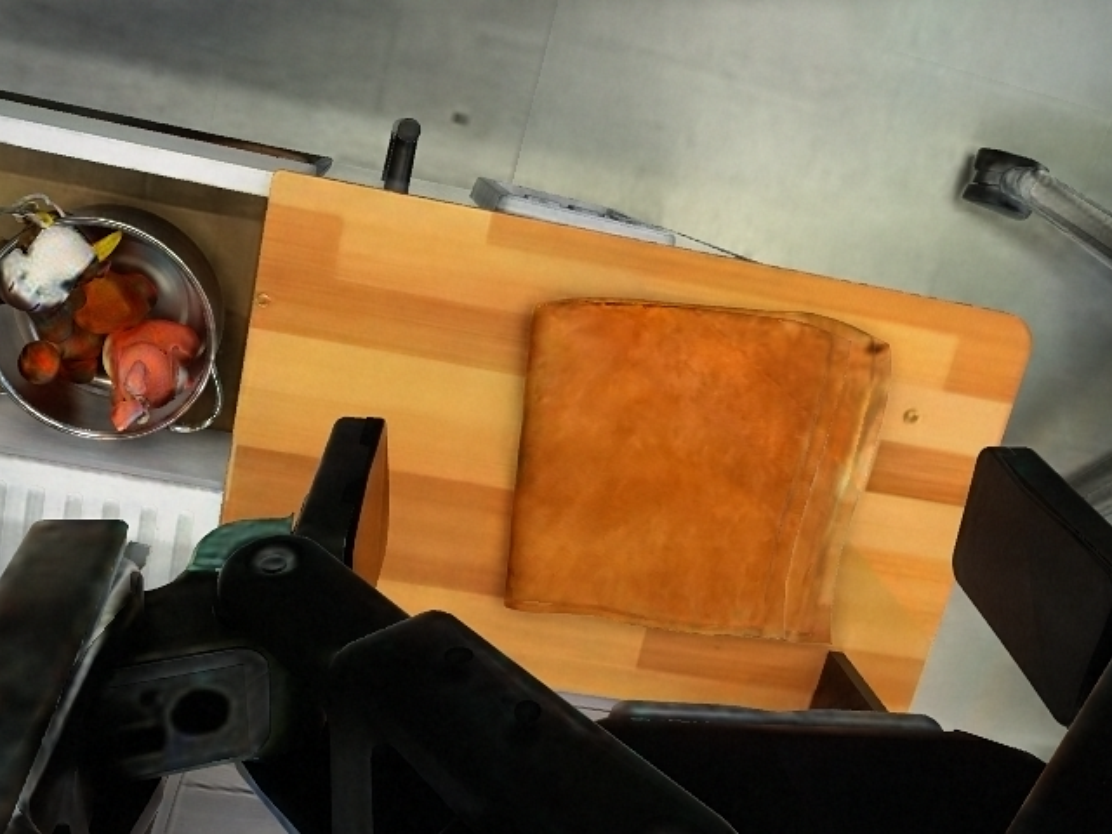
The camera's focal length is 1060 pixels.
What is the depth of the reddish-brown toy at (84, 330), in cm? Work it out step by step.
Actual size ≈ 7.9 cm
Edge pixels: (40, 383), (133, 272)
Apparent size = √((133 - 40)² + (383 - 272)²) = 145 px
Depth = focal length · actual size / apparent size = 1060 · 7.9 / 145 = 57.8 cm
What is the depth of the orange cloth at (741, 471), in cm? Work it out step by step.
Actual size ≈ 18.7 cm
Edge pixels: (517, 450), (863, 483)
Apparent size = √((863 - 517)² + (483 - 450)²) = 348 px
Depth = focal length · actual size / apparent size = 1060 · 18.7 / 348 = 57.0 cm
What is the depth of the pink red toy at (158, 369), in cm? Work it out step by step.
Actual size ≈ 4.5 cm
Edge pixels: (109, 377), (187, 365)
Apparent size = √((187 - 109)² + (377 - 365)²) = 79 px
Depth = focal length · actual size / apparent size = 1060 · 4.5 / 79 = 60.4 cm
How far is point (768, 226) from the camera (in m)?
1.116
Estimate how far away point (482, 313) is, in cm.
52.6
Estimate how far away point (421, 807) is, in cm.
9.9
